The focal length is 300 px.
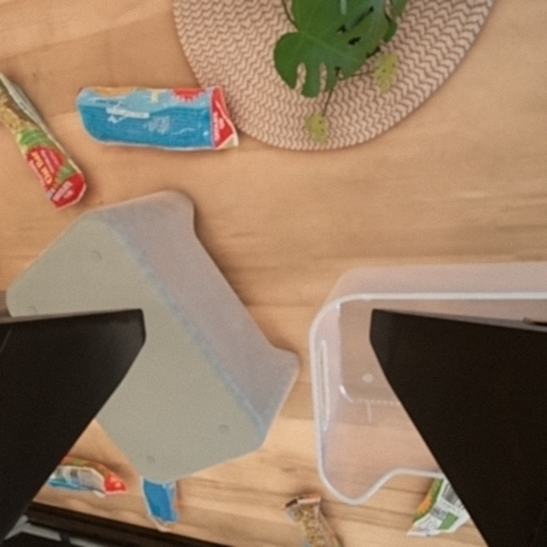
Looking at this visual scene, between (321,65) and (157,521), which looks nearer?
(321,65)

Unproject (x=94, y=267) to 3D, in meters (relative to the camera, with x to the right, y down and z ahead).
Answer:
(-0.106, -0.004, 0.176)

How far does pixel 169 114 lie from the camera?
201 mm

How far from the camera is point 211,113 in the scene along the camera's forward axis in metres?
0.20

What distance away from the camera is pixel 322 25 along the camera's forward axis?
5.05 inches

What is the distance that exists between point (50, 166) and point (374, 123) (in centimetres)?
24.4

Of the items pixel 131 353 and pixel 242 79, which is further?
pixel 242 79

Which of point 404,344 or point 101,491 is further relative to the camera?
point 101,491

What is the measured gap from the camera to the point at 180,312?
17.4 centimetres

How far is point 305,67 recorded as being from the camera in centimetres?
14.1

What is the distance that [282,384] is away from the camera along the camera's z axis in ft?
0.72

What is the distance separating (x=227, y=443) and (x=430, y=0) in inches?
11.33

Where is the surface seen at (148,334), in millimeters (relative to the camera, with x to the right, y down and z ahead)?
(-76, 37, 181)

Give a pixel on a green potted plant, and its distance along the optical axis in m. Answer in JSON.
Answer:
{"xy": [324, 23], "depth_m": 0.128}

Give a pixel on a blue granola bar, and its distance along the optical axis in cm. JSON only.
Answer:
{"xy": [200, 107], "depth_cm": 19.4}

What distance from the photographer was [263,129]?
0.678 feet

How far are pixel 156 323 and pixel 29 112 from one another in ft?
0.69

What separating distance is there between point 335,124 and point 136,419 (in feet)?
0.79

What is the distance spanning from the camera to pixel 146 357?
0.19 meters
